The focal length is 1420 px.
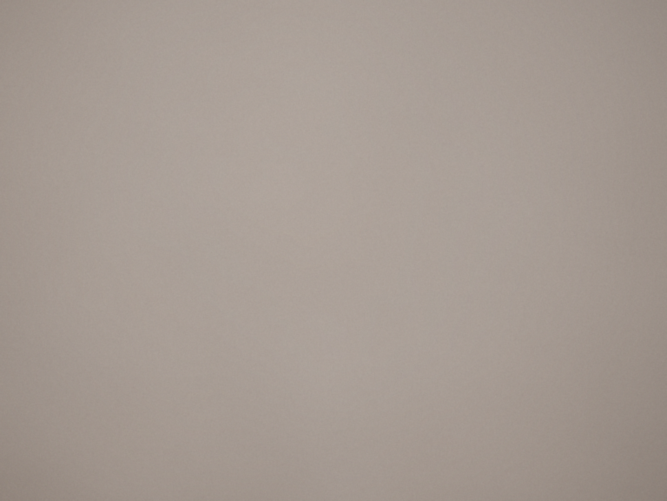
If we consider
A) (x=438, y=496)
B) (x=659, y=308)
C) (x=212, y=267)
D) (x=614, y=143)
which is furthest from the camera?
(x=438, y=496)

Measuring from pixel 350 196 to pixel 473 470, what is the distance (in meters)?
0.29

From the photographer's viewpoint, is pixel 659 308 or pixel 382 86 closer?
pixel 382 86

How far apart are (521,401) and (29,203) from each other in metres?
0.42

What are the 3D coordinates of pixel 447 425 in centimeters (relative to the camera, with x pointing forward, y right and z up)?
(115.6, 9.3, -14.2)

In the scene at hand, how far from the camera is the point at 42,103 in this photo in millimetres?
1047

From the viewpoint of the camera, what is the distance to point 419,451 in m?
1.18

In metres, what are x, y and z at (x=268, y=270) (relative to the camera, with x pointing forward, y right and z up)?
(1.097, -0.050, -0.016)

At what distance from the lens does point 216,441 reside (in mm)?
1235

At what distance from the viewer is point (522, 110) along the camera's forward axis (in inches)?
37.50

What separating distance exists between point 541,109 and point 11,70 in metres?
0.38

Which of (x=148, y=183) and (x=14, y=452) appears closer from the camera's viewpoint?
(x=148, y=183)

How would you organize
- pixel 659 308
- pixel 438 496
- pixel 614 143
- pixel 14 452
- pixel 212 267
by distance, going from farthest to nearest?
1. pixel 14 452
2. pixel 438 496
3. pixel 212 267
4. pixel 659 308
5. pixel 614 143

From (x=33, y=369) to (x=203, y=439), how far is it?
16.0 centimetres

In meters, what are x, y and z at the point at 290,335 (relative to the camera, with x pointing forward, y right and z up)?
(1.134, -0.034, -0.068)

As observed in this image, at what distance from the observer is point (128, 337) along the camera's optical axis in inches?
46.44

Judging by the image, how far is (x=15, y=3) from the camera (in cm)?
99.6

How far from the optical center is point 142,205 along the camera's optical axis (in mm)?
1086

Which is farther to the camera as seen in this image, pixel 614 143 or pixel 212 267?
pixel 212 267

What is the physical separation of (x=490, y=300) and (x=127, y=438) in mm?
382

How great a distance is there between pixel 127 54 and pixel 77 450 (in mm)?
438

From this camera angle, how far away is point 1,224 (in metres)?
1.13

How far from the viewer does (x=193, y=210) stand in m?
1.08
